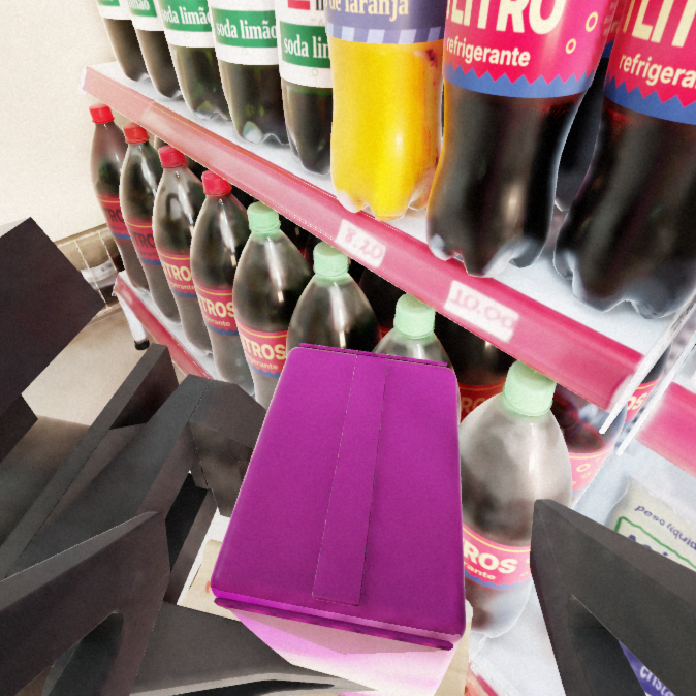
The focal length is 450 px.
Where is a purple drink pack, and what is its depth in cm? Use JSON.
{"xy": [344, 465], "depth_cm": 8.0}
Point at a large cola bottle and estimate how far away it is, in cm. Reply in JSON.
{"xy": [497, 113], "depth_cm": 22.6}
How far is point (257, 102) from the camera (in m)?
0.424
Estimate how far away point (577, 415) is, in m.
0.351
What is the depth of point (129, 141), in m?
0.606
